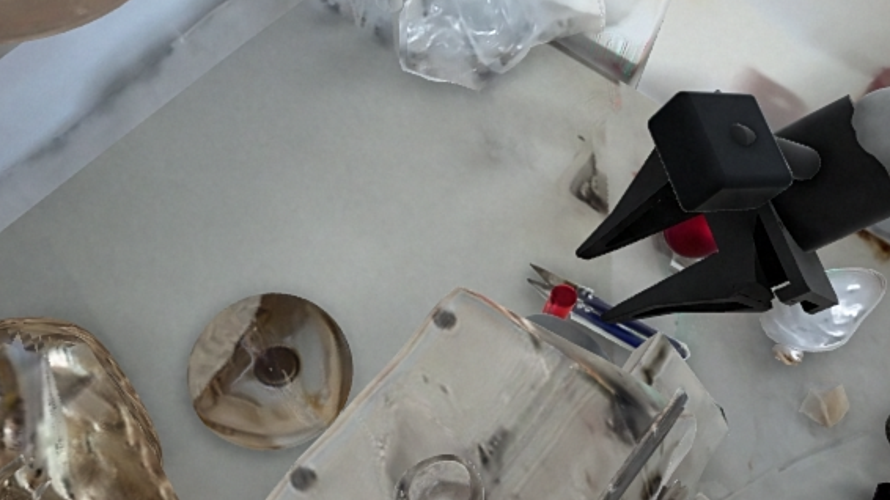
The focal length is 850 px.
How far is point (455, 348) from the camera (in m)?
0.289
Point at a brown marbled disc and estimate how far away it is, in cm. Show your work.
Pixel: (277, 373)
Edge pixels: (187, 371), (353, 371)
Size in the image = 353 - 187 = 166 px
Physical size: about 9.2 cm
Depth = focal length * physical size / size in the image = 850 * 9.2 / 166 = 47.1 cm
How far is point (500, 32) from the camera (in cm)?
55.8
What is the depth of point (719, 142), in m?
0.306
